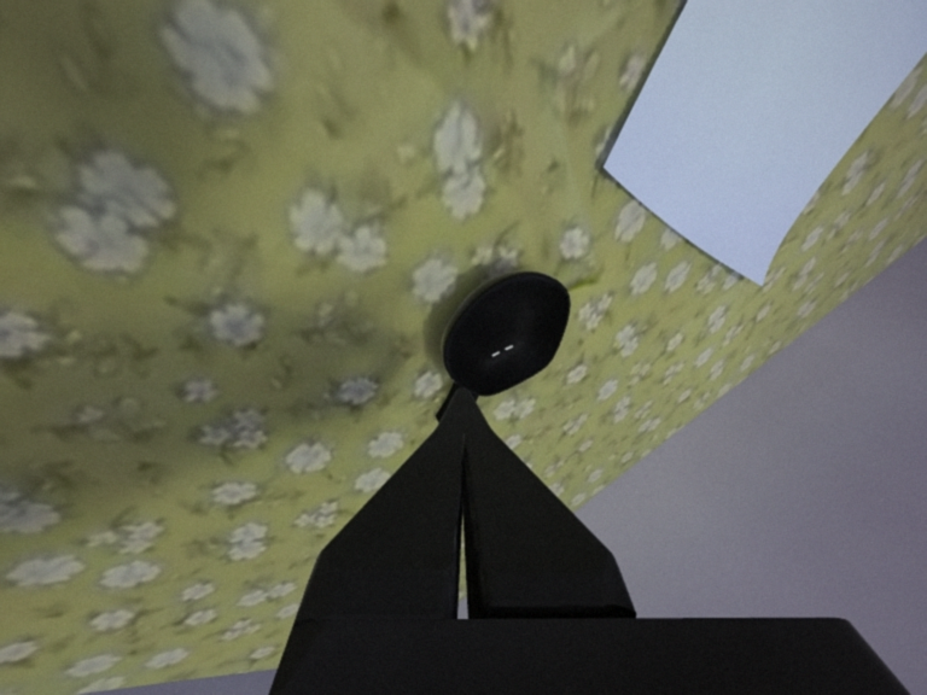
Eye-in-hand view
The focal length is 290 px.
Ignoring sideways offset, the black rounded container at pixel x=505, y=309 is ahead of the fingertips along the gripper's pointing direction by 5.8 centimeters.
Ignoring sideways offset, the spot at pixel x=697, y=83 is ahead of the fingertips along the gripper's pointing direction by 9.4 centimeters.
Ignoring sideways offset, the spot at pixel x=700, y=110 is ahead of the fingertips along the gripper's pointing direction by 9.8 centimeters.
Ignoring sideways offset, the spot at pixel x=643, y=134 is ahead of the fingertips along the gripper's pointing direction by 8.3 centimeters.
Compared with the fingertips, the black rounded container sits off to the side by 2.3 centimeters to the right.
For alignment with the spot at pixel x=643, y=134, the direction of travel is right.
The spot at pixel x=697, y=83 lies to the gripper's right.
